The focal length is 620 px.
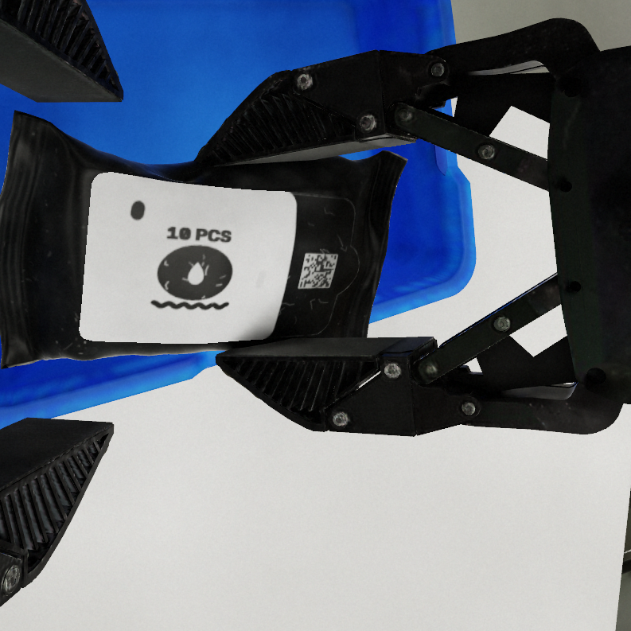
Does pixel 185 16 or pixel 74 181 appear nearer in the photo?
pixel 74 181

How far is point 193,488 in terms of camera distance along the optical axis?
43.5cm

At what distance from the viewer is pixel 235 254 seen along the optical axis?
0.638 ft

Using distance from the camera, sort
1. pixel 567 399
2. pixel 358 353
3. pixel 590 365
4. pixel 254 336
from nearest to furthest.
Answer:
1. pixel 590 365
2. pixel 567 399
3. pixel 358 353
4. pixel 254 336

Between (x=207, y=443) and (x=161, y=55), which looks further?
(x=207, y=443)

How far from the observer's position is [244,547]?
0.461m

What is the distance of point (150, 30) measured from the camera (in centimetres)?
36.6

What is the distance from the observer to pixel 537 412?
0.167m

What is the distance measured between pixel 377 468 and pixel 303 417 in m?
0.322

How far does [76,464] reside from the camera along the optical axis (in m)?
0.160

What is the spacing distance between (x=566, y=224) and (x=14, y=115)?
145 mm

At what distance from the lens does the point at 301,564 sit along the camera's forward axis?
0.486 m

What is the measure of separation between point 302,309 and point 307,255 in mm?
21

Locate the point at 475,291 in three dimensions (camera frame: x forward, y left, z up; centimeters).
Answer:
(52.3, -13.7, 2.1)

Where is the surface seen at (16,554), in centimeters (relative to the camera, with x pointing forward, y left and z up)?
(13.9, 6.3, -5.0)

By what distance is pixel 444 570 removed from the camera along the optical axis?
556mm

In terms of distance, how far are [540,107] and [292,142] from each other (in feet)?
0.235
